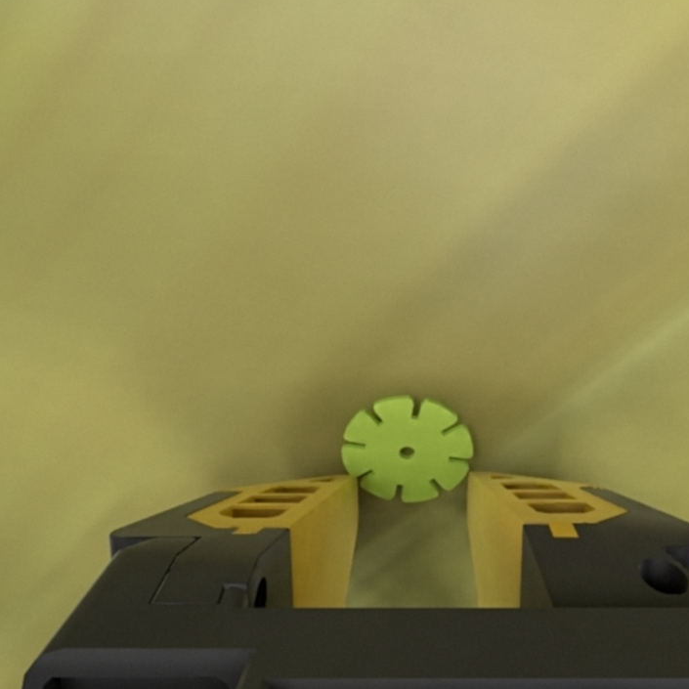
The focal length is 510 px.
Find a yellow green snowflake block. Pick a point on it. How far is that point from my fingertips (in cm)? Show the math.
Where the fingertips would meet: pixel (414, 500), depth ≈ 13.6 cm
Yellow green snowflake block: pixel (403, 470), depth ≈ 13.1 cm
Ahead = object depth - fingertip depth = 13.1 - 13.6 = -0.5 cm
Right of the fingertips ≈ -0.3 cm
Down from the fingertips ≈ -1.0 cm
Straight-line distance = √(ahead² + right² + down²) = √((-0.5)² + (-0.3)² + (-1.0)²) = 1.2 cm
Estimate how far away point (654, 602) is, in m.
0.061
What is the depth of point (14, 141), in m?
0.101
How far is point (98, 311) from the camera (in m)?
0.116
